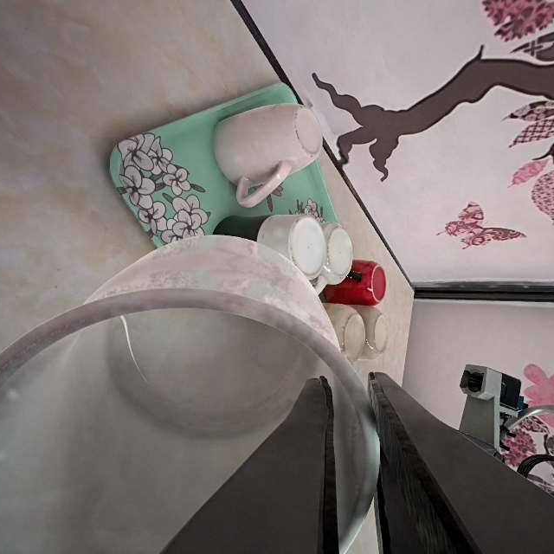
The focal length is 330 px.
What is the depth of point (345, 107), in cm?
55.0
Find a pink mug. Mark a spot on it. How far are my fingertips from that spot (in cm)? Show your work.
Where the fingertips would meet: pixel (347, 400), depth ≈ 9.6 cm
Pink mug: pixel (267, 132), depth ≈ 33.0 cm
Ahead = object depth − fingertip depth = 33.0 − 9.6 = 23.4 cm
Right of the fingertips ≈ -6.2 cm
Down from the fingertips ≈ -18.2 cm
Straight-line distance = √(ahead² + right² + down²) = √(23.4² + (-6.2)² + (-18.2)²) = 30.3 cm
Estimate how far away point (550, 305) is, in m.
0.881
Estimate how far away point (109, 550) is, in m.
0.085
